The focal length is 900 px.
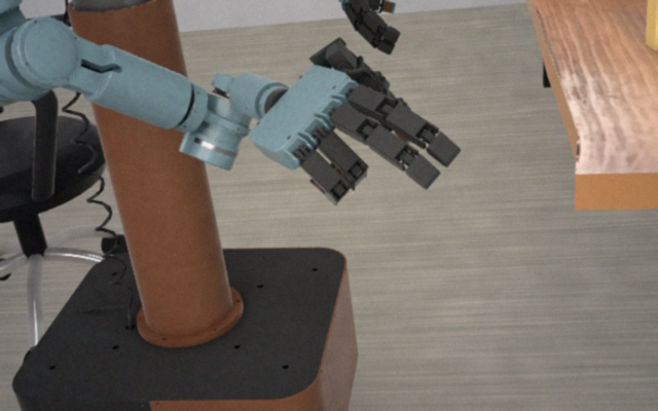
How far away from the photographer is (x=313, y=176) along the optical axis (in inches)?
33.77

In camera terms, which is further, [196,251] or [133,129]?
[196,251]

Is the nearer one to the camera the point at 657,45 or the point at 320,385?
the point at 657,45

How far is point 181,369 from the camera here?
1475 mm

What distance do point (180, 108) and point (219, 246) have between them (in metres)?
0.549

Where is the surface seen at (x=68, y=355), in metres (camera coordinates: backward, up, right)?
(-1.550, -0.259, -0.451)

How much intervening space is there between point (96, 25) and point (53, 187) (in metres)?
0.626

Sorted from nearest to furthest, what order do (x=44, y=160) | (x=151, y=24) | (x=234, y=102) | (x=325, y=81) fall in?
(x=325, y=81), (x=234, y=102), (x=151, y=24), (x=44, y=160)

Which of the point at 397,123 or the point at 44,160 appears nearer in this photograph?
the point at 397,123

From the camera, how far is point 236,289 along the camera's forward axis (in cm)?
167.6

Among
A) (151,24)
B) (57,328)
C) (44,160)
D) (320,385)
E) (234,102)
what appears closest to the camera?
(234,102)

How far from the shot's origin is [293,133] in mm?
872

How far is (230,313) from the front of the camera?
5.192 feet

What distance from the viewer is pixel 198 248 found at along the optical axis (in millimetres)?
1485

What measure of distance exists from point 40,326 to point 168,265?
626 millimetres

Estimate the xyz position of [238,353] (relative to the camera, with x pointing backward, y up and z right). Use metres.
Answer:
(-1.495, -0.248, -0.152)

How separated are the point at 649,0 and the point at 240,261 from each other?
924 millimetres

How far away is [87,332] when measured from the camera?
63.20 inches

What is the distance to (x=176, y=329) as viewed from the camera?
1535 millimetres

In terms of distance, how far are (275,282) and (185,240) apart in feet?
0.884

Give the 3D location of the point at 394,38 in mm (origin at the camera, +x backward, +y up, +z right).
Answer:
(-1574, 293, 115)

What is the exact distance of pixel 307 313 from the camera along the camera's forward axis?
157.6 cm

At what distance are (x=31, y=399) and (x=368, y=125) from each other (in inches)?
35.40
